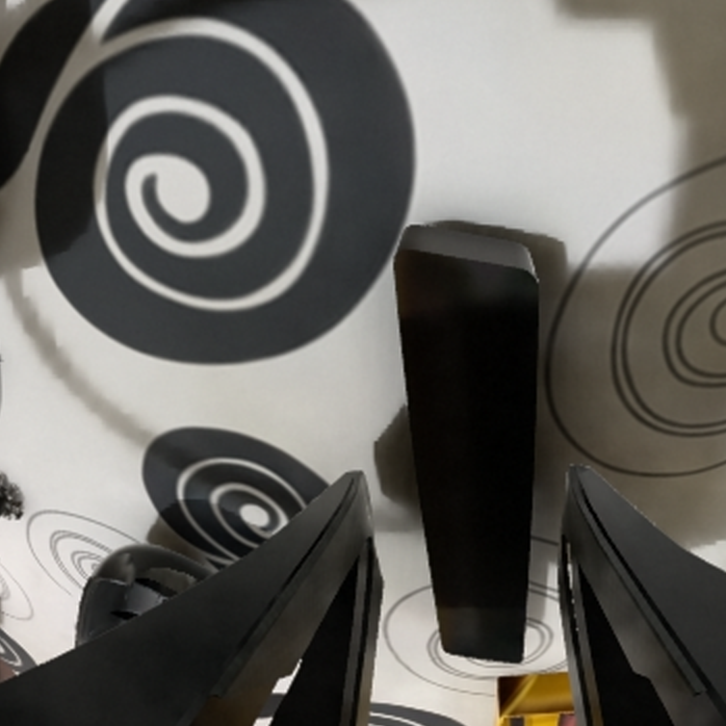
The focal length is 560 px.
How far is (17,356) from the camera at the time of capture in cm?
11.5

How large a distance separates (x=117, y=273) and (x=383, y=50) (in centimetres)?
6.2

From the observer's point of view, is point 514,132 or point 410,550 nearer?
point 514,132

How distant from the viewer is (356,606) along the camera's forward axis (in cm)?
9.0

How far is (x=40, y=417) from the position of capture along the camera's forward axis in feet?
0.405

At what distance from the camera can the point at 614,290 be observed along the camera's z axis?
0.083m

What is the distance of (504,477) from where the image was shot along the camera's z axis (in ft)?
0.299

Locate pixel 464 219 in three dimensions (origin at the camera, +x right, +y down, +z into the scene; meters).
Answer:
(0.015, -0.021, 0.081)

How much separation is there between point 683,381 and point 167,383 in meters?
0.097

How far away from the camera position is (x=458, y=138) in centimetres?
7.5

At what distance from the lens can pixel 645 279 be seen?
0.081m

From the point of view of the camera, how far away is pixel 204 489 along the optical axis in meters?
0.123

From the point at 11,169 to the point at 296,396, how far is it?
0.233 ft

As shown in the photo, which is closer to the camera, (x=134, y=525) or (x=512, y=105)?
(x=512, y=105)

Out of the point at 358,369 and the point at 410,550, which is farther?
the point at 410,550

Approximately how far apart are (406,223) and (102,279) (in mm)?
59

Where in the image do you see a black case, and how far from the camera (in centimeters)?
[458,333], 7.8 centimeters

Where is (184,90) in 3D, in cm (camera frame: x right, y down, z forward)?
(-3.0, -4.0, 7.8)
